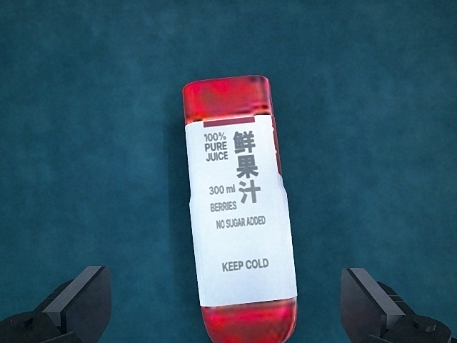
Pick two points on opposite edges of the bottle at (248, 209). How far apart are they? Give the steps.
Real size ≈ 5.8 cm
Edges: (190, 216), (288, 206)
Apparent size = sqrt((288 - 190)^2 + (216 - 206)^2) = 99 px
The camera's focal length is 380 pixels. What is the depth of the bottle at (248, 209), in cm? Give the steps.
Distance from the camera = focal length * real size / apparent size = 380 * 5.8 / 99 = 22.3 cm
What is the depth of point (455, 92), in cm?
29.1
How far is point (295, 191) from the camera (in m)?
0.280
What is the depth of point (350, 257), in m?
0.272
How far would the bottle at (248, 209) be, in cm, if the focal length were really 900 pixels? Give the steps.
Distance from the camera = focal length * real size / apparent size = 900 * 5.8 / 99 = 52.7 cm
